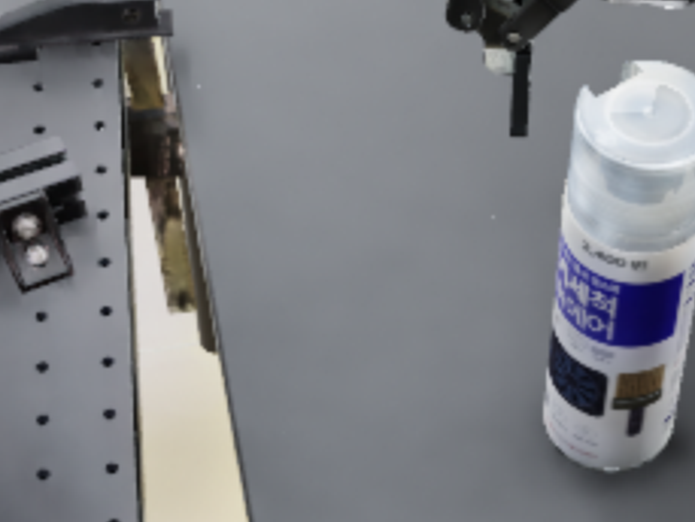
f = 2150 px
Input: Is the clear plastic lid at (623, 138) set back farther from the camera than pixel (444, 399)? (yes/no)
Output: no
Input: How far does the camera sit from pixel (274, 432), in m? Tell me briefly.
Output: The estimated depth of pixel (274, 432) from the camera is 1.001 m.
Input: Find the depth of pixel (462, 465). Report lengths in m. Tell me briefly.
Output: In this image, the depth of pixel (462, 465) is roughly 0.987 m.
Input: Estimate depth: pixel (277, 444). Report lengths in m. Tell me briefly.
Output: The camera is separated from pixel (277, 444) by 0.997 m.
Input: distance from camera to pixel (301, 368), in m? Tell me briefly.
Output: Seen from the camera, pixel (301, 368) lies at a depth of 1.024 m.
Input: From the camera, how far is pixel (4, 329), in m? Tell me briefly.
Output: Measured from the camera, pixel (4, 329) is 1.018 m away.
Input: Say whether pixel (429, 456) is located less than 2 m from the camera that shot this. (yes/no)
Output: yes
